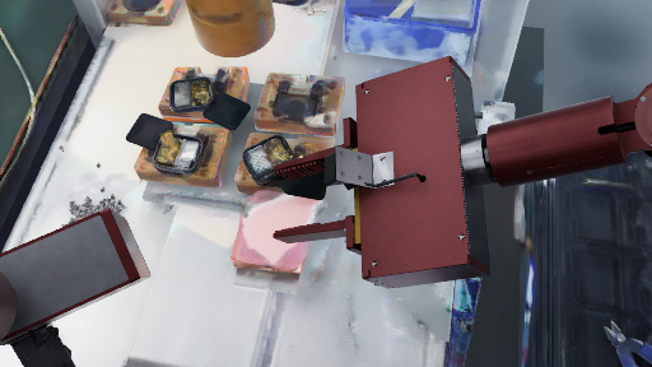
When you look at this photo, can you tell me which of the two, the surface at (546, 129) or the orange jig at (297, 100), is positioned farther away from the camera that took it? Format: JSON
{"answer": "orange jig at (297, 100)"}
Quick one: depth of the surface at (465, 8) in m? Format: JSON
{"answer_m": 0.776}
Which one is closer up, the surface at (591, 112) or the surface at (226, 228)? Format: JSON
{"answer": "surface at (591, 112)"}
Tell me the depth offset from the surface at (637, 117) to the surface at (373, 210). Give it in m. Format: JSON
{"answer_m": 0.070}
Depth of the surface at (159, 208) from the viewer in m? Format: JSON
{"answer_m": 0.723}
